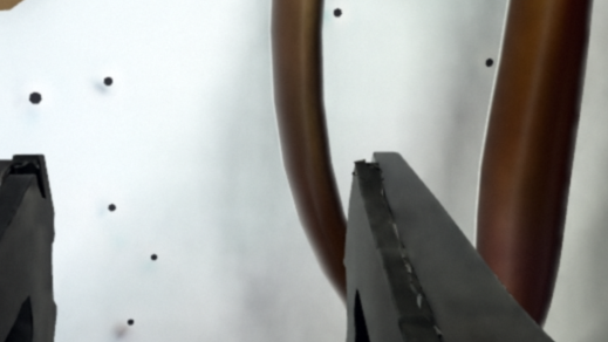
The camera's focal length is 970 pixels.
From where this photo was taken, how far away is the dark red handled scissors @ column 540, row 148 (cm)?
Approximately 15.4 cm.
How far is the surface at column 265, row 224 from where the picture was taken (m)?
Approximately 0.195 m.
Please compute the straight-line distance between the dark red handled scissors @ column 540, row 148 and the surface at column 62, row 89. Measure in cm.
Approximately 8.6 cm.
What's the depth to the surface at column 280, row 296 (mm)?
Approximately 200 mm.
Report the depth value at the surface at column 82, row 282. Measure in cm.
Approximately 18.8 cm.
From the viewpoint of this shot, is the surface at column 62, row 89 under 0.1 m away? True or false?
False.
